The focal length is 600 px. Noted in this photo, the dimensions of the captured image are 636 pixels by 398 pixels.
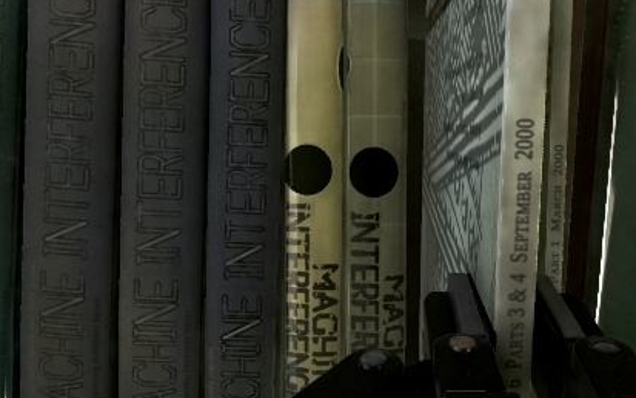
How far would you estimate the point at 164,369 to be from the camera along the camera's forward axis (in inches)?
11.69

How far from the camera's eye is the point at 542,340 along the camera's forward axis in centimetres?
13.1

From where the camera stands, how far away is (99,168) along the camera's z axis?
0.948 ft

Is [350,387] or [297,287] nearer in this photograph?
[350,387]

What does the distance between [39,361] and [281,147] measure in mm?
153

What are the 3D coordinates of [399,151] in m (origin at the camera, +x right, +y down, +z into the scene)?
(0.039, -0.022, 0.284)

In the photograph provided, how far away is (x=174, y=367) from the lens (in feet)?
0.975

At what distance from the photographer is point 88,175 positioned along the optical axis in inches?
11.35

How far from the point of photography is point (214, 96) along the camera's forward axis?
0.287m

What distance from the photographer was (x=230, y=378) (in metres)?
0.295

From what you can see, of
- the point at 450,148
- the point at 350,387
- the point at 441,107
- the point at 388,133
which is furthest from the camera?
the point at 388,133

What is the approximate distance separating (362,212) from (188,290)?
0.091 meters

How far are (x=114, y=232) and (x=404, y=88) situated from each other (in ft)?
0.497

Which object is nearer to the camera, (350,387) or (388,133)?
(350,387)

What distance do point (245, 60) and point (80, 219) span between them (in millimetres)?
105

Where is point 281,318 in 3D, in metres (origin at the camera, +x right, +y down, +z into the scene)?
(-0.019, 0.061, 0.311)

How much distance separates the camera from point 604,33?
0.222 meters
